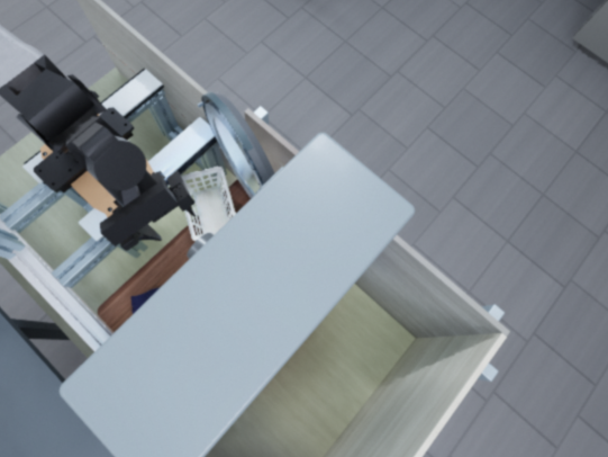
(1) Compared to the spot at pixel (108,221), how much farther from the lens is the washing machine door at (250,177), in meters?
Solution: About 0.26 m
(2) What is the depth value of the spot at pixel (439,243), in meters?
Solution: About 1.87 m
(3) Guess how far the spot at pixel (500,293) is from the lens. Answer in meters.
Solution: About 1.82 m
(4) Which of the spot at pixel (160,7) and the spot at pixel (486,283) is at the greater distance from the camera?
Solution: The spot at pixel (160,7)
